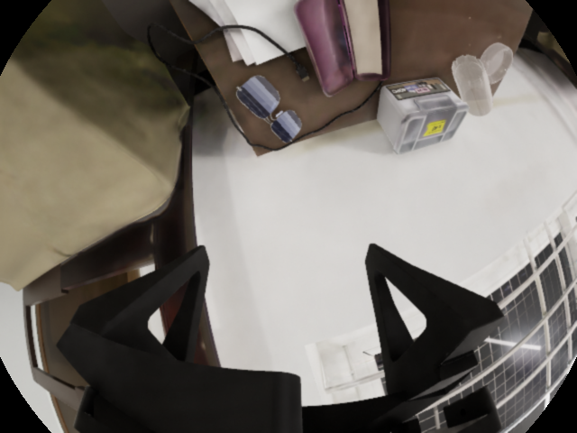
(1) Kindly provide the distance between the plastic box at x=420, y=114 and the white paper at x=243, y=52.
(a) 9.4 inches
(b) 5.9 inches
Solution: a
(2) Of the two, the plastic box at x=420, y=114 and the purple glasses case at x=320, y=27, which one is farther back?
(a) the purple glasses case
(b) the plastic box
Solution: b
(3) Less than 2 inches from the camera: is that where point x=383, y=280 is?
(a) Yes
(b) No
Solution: b
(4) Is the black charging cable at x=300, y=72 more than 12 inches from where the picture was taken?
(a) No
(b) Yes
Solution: a
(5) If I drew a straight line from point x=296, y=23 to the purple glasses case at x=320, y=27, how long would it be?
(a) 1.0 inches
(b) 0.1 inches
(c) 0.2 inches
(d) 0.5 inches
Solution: a
